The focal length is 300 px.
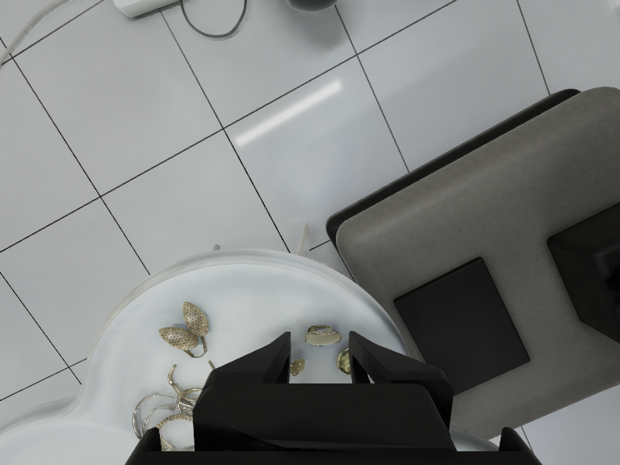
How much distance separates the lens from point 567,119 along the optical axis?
429mm

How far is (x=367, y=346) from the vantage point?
0.437ft

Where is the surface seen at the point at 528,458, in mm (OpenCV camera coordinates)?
(51, 53, 72)

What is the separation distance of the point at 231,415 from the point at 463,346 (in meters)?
0.50

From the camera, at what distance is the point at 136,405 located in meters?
0.20

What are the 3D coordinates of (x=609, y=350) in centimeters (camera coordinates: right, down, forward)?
(48.1, 19.0, 48.9)

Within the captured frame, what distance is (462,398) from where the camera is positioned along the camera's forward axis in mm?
511

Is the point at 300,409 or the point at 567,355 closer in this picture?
the point at 300,409

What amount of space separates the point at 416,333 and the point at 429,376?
1.384ft

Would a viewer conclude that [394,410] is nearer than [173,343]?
Yes

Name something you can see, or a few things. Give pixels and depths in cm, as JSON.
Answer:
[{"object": "perforated butterfly earring", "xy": [197, 320], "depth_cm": 18.0}, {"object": "pale grey cable", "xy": [11, 45], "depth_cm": 58.5}, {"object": "white silver rimmed earring", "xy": [326, 337], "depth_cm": 17.7}]

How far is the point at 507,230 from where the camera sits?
45.4 cm

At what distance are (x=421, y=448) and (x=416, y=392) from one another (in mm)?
18

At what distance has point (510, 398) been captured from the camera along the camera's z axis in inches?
20.05

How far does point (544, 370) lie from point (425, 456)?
1.910 feet

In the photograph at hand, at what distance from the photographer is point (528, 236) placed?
17.91 inches

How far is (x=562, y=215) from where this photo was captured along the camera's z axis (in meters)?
0.45

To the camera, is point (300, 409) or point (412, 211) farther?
point (412, 211)
